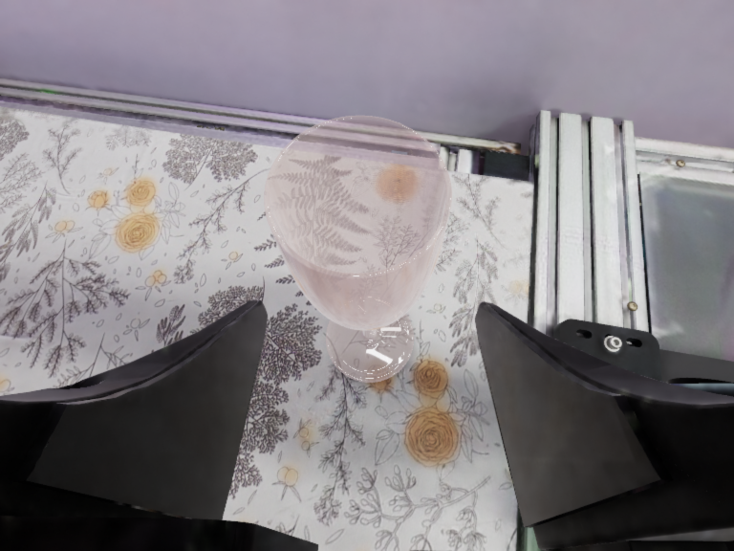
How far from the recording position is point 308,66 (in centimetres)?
38.2

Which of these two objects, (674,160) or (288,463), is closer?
(288,463)

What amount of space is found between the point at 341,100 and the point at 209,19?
14.2cm

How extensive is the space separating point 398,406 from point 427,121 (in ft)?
1.001

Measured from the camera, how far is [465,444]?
0.905ft

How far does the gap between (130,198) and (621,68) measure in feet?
1.478

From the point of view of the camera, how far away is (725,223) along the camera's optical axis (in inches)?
12.96

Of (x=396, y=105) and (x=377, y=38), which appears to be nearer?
(x=377, y=38)

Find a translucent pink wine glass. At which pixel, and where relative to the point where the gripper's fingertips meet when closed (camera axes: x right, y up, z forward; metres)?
[382, 242], offset (0.006, 0.025, 0.037)

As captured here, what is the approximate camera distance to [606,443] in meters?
0.071

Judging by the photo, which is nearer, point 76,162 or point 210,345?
point 210,345

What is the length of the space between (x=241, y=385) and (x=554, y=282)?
282mm

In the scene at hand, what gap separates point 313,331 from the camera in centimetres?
30.7

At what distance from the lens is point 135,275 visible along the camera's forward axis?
0.328 metres

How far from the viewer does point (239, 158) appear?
36.7 centimetres

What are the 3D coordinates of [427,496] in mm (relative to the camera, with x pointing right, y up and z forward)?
(42, -153, 265)

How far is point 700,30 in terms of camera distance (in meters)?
0.287

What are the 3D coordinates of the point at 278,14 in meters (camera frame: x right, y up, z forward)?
(-0.078, 0.229, 0.336)
